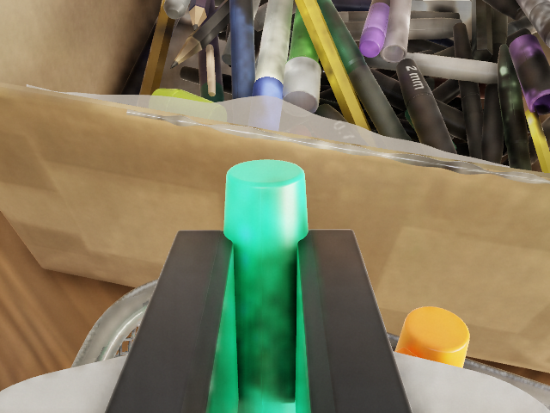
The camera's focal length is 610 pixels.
<question>So how far is the yellow pencil @ x=346, y=96 from the spot at x=363, y=151? Answer in a sentence.</question>
<answer>In the real scene, the yellow pencil @ x=346, y=96 and the spot at x=363, y=151 are separated by 98mm, point to point.</answer>
<question>the depth at the yellow pencil @ x=346, y=96? Tell me briefly.</question>
<answer>The yellow pencil @ x=346, y=96 appears at a camera distance of 222mm.</answer>
<question>Could you figure out which of the spot at x=455, y=342 and the spot at x=383, y=5 is farther away? Answer in a sentence.</question>
<answer>Of the spot at x=455, y=342 and the spot at x=383, y=5, the more remote from the camera is the spot at x=383, y=5.</answer>
<question>Report the depth value at the spot at x=487, y=265. Tell me briefly.</question>
<answer>The spot at x=487, y=265 sits 160mm from the camera.</answer>
<question>Which of the two, the spot at x=363, y=151 or the spot at x=377, y=23, is further from the camera? Answer in a sentence.</question>
<answer>Between the spot at x=363, y=151 and the spot at x=377, y=23, the more distant from the lens is the spot at x=377, y=23.</answer>
